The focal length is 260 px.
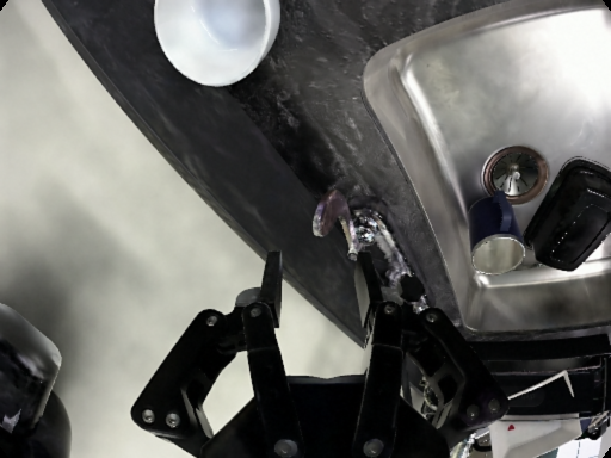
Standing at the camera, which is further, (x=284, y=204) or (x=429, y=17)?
(x=284, y=204)

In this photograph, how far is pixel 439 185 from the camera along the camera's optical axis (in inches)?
13.93

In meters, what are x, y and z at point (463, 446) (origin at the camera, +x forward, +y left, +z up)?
(0.161, -0.161, -0.222)

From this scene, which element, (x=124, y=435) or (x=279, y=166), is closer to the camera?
(x=124, y=435)

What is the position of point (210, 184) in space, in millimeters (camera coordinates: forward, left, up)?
(220, 85, 40)

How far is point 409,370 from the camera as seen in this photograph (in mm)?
482

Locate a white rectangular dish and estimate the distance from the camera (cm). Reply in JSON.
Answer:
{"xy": [504, 444], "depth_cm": 25.1}

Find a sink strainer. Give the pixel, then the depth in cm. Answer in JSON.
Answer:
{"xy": [513, 175], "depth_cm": 30.9}

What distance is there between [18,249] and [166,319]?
13.9cm

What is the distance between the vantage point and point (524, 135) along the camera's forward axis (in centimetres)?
25.3

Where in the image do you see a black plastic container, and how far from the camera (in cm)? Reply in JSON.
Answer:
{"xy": [551, 235], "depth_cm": 28.1}

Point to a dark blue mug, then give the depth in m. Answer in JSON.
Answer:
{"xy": [508, 248], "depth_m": 0.337}

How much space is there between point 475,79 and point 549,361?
625 mm

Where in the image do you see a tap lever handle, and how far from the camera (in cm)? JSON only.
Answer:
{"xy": [338, 205], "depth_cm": 20.1}

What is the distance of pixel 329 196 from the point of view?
0.610ft

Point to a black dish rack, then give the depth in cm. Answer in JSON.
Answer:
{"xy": [511, 358], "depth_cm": 34.8}

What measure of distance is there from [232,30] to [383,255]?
0.302m

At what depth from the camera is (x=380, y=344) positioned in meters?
0.088

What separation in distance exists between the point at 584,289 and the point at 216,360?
64.5 cm

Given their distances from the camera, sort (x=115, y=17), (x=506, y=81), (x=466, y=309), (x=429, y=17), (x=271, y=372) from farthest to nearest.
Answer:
1. (x=466, y=309)
2. (x=506, y=81)
3. (x=115, y=17)
4. (x=429, y=17)
5. (x=271, y=372)

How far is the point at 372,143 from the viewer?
229 millimetres

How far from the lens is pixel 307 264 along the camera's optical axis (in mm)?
296

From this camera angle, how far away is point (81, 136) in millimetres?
147
